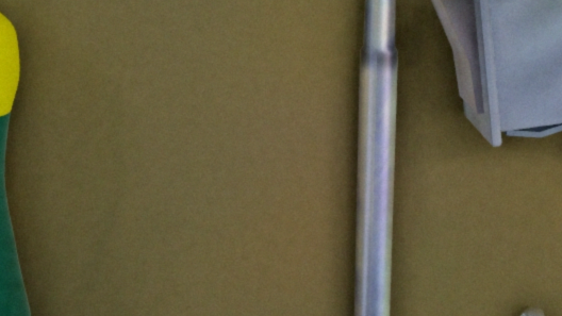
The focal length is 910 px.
**please estimate depth for the grey switch block at 511,42
Give it in centimetres. No need to be exact.**
Roughly 15 cm.

**distance camera the long silver metal rod at 379,96
Give it in centimetres. No need to be exact.**
Roughly 17 cm.

**What's the camera depth reading for the surface at 461,1? Give it in centimetres. No need to be exact.**
Roughly 15 cm.

**Of the two, the surface at 536,63 and the surface at 479,234, which is closest to the camera?**
The surface at 536,63.

**Depth reading at the surface at 382,270? Give it in centimetres. No need to be exact.**
Roughly 18 cm.

**Compute the norm of the vector from the surface at 461,229 to the surface at 382,270. Give it in centimetres. No need to be exact.**
Roughly 2 cm.

**Depth to the surface at 135,260, please. Give it in centimetres. No need to be exact.**
Roughly 19 cm.

